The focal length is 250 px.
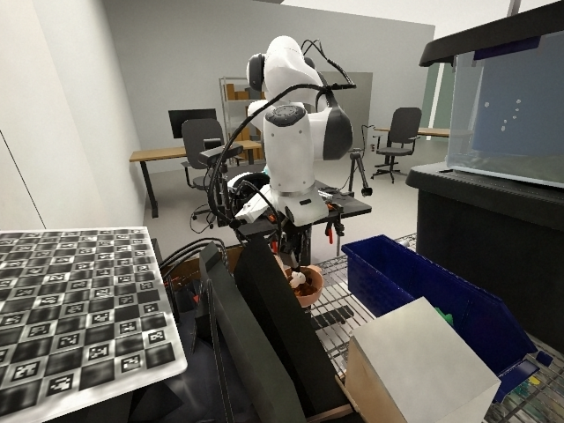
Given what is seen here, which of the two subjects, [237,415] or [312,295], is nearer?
[237,415]

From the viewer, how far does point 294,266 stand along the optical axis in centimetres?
52.7

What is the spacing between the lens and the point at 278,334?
266 mm

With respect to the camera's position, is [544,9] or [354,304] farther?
[354,304]

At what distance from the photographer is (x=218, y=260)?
30.2 cm

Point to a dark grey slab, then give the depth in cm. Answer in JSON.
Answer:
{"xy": [283, 396], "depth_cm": 20.5}

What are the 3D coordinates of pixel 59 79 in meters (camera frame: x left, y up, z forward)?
(1.112, 0.658, 1.233)

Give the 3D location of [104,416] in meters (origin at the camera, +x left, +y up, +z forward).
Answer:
(0.137, -0.159, 0.190)

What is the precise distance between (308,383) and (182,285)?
1.024ft

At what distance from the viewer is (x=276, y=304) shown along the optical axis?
0.289m

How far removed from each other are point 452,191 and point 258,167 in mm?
1509

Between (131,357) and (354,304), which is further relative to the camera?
(354,304)

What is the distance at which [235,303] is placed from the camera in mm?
253

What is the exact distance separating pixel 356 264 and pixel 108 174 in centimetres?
193.4

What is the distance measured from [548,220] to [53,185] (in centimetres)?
139.9

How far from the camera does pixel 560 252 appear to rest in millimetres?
423

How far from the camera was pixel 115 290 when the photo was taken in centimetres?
25.6

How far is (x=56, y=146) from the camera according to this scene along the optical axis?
1028 mm
